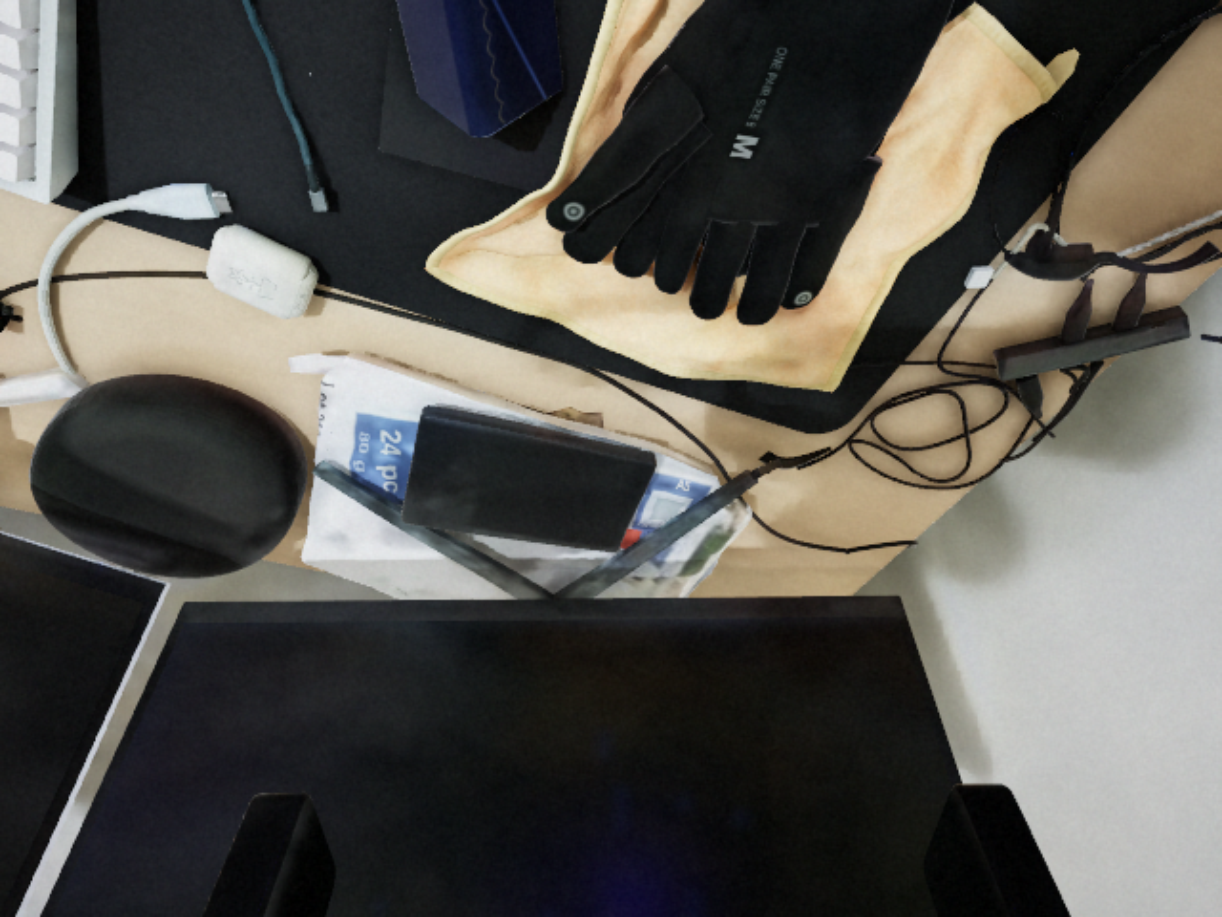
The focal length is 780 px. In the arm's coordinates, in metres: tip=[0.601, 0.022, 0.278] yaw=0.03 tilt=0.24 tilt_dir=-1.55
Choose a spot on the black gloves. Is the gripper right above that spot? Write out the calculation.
Black gloves: pixel (770, 130)
Spot straight below the gripper: (619, 17)
Gap right in the image ≈ 0.074 m
Gap up in the image ≈ -0.052 m
Image right, in the arm's axes = (cos(yaw), sin(yaw)) = (cos(0.03), sin(0.03)) = (1.000, 0.030)
Image up, in the arm's axes = (-sin(yaw), cos(yaw)) = (-0.030, 1.000)
Move = gap right × image right + gap up × image up = 0.074 × (1.000, 0.030) + (-0.052) × (-0.030, 1.000) = (0.076, -0.050) m
Target = tip + move = (0.601, 0.022) + (0.076, -0.050) = (0.677, -0.028) m
Length of the move = √(0.076² + (-0.050)²) = 0.091 m
Lined up (within 0.02 m)? 0.091 ≥ 0.02, so no
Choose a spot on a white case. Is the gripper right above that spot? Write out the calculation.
White case: pixel (237, 274)
Spot straight below the gripper: (619, 17)
Gap right in the image ≈ -0.223 m
Gap up in the image ≈ -0.145 m
Image right, in the arm's axes = (cos(yaw), sin(yaw)) = (cos(0.03), sin(0.03)) = (1.000, 0.030)
Image up, in the arm's axes = (-sin(yaw), cos(yaw)) = (-0.030, 1.000)
Move = gap right × image right + gap up × image up = -0.223 × (1.000, 0.030) + (-0.145) × (-0.030, 1.000) = (-0.219, -0.152) m
Target = tip + move = (0.601, 0.022) + (-0.219, -0.152) = (0.382, -0.130) m
Length of the move = √((-0.219)² + (-0.152)²) = 0.267 m
Lined up (within 0.02 m)? 0.267 ≥ 0.02, so no
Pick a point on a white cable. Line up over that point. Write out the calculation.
White cable: pixel (209, 205)
Spot straight below the gripper: (619, 17)
Gap right in the image ≈ -0.231 m
Gap up in the image ≈ -0.109 m
Image right, in the arm's axes = (cos(yaw), sin(yaw)) = (cos(0.03), sin(0.03)) = (1.000, 0.030)
Image up, in the arm's axes = (-sin(yaw), cos(yaw)) = (-0.030, 1.000)
Move = gap right × image right + gap up × image up = -0.231 × (1.000, 0.030) + (-0.109) × (-0.030, 1.000) = (-0.228, -0.116) m
Target = tip + move = (0.601, 0.022) + (-0.228, -0.116) = (0.373, -0.094) m
Length of the move = √((-0.228)² + (-0.116)²) = 0.256 m
Lined up already (within 0.02 m)? 0.256 ≥ 0.02, so no
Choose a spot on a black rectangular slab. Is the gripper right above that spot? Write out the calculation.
Black rectangular slab: pixel (577, 493)
Spot straight below the gripper: (619, 17)
Gap right in the image ≈ -0.027 m
Gap up in the image ≈ -0.315 m
Image right, in the arm's axes = (cos(yaw), sin(yaw)) = (cos(0.03), sin(0.03)) = (1.000, 0.030)
Image up, in the arm's axes = (-sin(yaw), cos(yaw)) = (-0.030, 1.000)
Move = gap right × image right + gap up × image up = -0.027 × (1.000, 0.030) + (-0.315) × (-0.030, 1.000) = (-0.018, -0.316) m
Target = tip + move = (0.601, 0.022) + (-0.018, -0.316) = (0.583, -0.294) m
Length of the move = √((-0.018)² + (-0.316)²) = 0.317 m
Lined up (within 0.02 m)? 0.317 ≥ 0.02, so no
